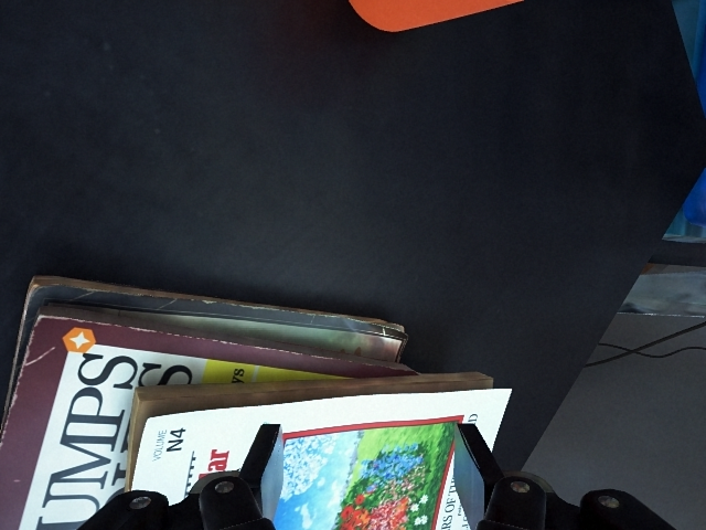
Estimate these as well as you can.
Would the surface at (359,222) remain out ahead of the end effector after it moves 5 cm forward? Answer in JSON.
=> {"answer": true}
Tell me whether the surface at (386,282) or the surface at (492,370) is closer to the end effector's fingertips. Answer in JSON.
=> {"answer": "surface at (386,282)"}
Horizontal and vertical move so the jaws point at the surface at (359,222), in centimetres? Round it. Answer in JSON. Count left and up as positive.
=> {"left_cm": 0, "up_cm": 7}
